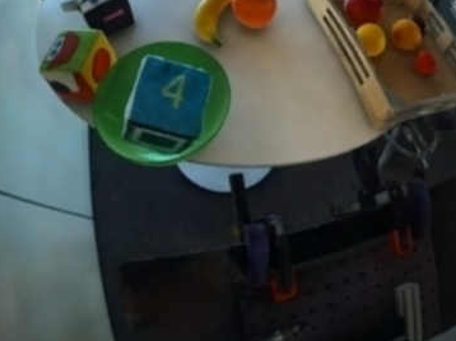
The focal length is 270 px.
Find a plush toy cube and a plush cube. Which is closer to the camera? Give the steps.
Plush toy cube: pixel (170, 99), depth ~ 26.7 cm
Plush cube: pixel (117, 13), depth ~ 38.3 cm
Compare the depths: 26.7 < 38.3
Closer to the camera: plush toy cube
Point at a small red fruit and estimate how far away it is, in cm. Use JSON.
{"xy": [423, 59], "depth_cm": 34.6}
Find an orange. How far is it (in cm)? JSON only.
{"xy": [259, 1], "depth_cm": 35.5}
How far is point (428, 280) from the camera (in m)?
0.273
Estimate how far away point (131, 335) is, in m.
0.284
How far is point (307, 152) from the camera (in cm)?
34.2
